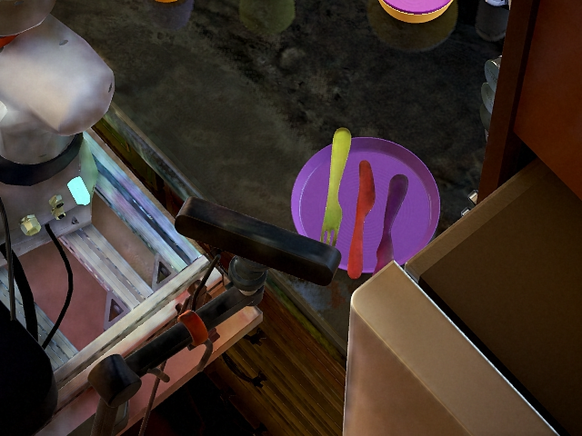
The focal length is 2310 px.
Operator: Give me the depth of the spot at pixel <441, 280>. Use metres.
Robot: 1.95 meters
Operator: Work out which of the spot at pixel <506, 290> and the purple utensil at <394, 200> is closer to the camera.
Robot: The spot at pixel <506, 290>
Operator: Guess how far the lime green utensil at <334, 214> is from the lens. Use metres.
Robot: 2.88 meters
